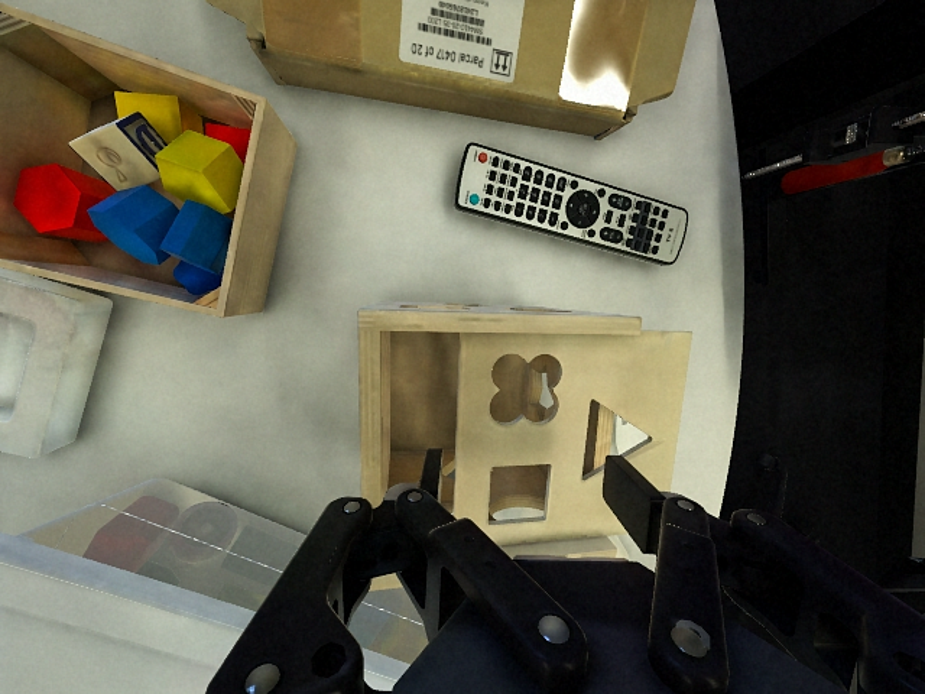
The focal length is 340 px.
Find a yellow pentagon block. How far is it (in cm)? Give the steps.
Position in the image: (207, 182)
Edge pixels: (190, 199), (208, 137)
Size in pixels = sqrt((208 - 190)^2 + (199 - 137)^2) = 65 px
True size ≈ 3.7 cm
Distance = focal length * true size / size in pixels = 340 * 3.7 / 65 = 19.4 cm
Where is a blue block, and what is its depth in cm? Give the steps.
Position in the image: (208, 232)
Edge pixels: (188, 262), (214, 209)
Size in pixels = sqrt((214 - 188)^2 + (262 - 209)^2) = 59 px
True size ≈ 3.6 cm
Distance = focal length * true size / size in pixels = 340 * 3.6 / 59 = 20.7 cm
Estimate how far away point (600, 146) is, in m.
0.297
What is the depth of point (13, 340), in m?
0.233
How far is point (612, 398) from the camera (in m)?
0.189
